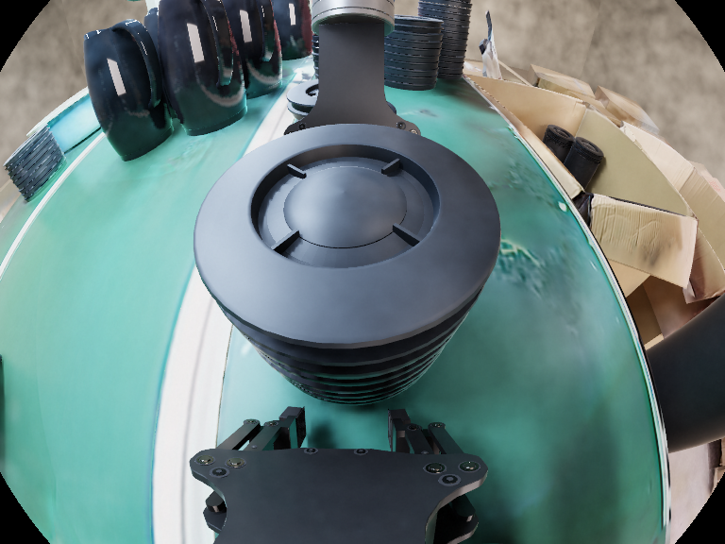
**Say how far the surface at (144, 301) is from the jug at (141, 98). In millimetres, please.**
328 mm

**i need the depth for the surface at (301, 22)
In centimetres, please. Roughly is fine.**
53 cm

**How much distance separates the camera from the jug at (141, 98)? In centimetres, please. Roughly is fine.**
28 cm

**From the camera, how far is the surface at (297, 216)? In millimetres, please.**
94 mm

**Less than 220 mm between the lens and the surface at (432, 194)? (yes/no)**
yes

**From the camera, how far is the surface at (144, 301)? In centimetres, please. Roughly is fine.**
19 cm

